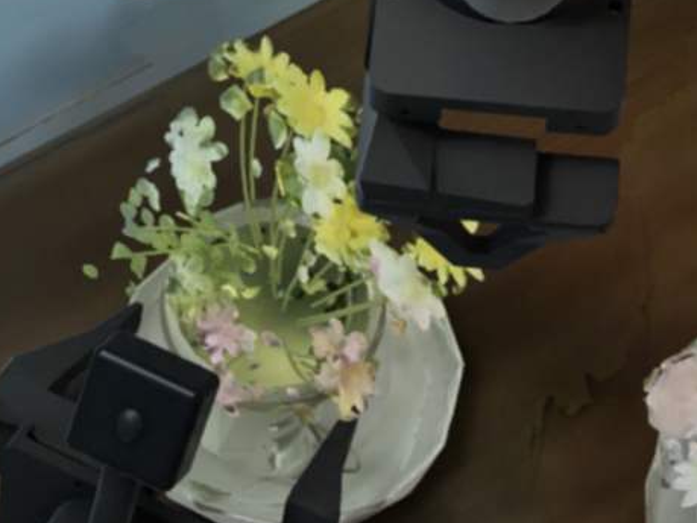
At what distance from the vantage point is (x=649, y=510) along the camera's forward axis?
1.374 meters

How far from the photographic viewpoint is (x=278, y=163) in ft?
4.210

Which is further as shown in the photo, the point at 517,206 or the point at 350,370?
the point at 350,370

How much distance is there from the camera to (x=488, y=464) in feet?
4.570

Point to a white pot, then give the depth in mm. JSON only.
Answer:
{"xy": [313, 272], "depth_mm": 1345}

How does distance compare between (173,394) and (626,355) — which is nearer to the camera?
(173,394)

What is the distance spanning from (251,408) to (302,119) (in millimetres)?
122

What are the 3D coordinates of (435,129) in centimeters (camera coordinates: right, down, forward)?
(2.2, -3.4, 90.7)

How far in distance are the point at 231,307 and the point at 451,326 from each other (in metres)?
0.180

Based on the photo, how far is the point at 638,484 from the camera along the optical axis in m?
1.391

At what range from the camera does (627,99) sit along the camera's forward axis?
146.7 cm

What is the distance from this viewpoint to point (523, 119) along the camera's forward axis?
4.794 ft

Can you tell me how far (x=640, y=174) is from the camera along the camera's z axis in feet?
4.763

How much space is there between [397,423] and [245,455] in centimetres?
6.6

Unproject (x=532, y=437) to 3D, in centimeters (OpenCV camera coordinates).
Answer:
(7.3, 7.0, 139.9)

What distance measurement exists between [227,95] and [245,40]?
210 millimetres

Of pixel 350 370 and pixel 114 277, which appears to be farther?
pixel 114 277

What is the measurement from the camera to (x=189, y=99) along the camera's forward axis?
4.793 feet
